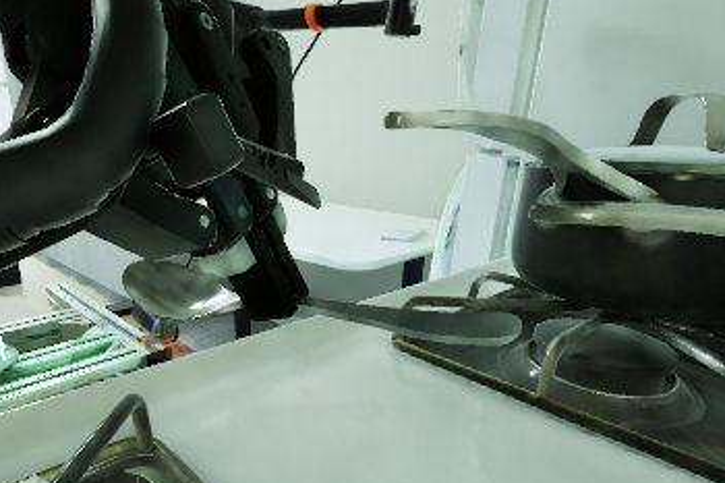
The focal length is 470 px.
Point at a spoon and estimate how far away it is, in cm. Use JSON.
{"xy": [436, 332], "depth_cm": 15.4}
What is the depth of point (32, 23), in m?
0.112
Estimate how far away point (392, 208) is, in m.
2.021
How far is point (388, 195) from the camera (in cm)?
202.1
